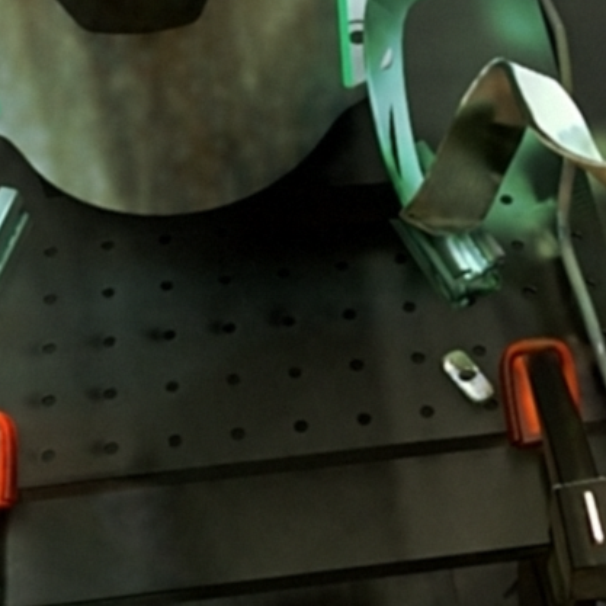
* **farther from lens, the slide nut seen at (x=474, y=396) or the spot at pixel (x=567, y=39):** The spot at pixel (x=567, y=39).
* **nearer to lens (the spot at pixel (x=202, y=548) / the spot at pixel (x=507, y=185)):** The spot at pixel (x=202, y=548).
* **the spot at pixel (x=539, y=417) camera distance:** 46 cm.
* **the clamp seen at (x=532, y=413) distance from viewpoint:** 47 cm.
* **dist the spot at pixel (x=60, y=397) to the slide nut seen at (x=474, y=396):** 17 cm.
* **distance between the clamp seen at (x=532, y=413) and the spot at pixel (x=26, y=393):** 21 cm.
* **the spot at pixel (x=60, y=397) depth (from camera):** 50 cm.
